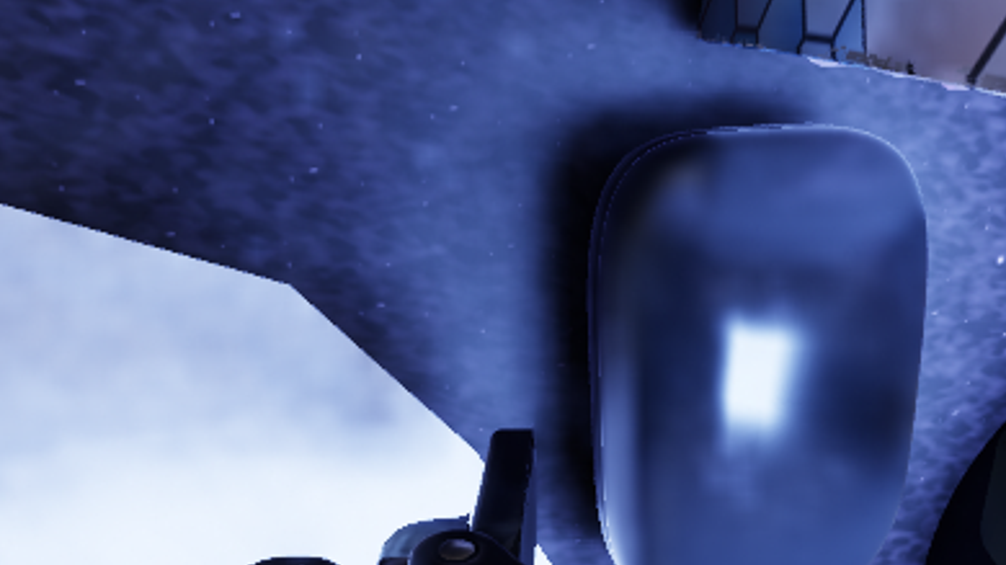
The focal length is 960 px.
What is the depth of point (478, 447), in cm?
18.8
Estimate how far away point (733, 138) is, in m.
0.153
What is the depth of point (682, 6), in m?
0.165
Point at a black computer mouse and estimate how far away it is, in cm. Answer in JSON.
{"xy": [754, 344], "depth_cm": 15.6}
